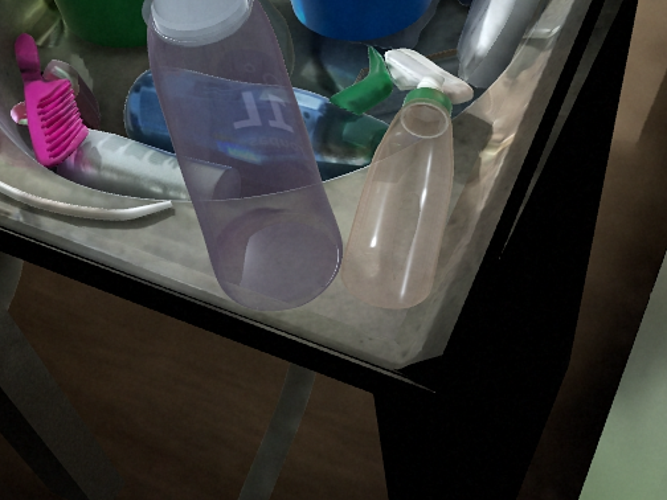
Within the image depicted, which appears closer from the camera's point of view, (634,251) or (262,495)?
(262,495)

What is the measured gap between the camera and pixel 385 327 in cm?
61.3

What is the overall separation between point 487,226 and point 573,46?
18.3 cm

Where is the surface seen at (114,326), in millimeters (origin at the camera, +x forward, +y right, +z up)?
(1635, -382, -133)

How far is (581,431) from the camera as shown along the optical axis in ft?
4.66

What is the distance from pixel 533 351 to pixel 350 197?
425mm

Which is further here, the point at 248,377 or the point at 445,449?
the point at 248,377

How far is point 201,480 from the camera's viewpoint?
1.44m

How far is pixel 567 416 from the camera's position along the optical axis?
1.44 meters

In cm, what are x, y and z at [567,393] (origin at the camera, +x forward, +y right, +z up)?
(146.1, 37.1, -22.8)

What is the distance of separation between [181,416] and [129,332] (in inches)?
7.88

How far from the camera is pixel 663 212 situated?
1660 millimetres

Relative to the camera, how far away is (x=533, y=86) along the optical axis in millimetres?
704

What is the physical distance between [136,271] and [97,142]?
16.7 cm

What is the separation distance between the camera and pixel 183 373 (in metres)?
1.56

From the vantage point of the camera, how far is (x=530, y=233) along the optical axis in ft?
2.50

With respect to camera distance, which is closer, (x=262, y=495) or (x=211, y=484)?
(x=262, y=495)
